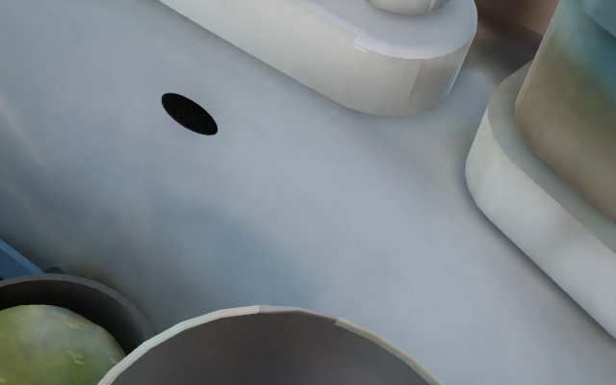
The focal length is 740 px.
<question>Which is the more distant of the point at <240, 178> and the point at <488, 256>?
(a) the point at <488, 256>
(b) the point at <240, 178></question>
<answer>b</answer>
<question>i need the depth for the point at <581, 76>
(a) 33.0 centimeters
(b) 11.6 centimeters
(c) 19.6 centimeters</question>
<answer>c</answer>
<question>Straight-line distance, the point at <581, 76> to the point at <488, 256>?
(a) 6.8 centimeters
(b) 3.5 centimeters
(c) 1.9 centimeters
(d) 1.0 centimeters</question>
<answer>a</answer>
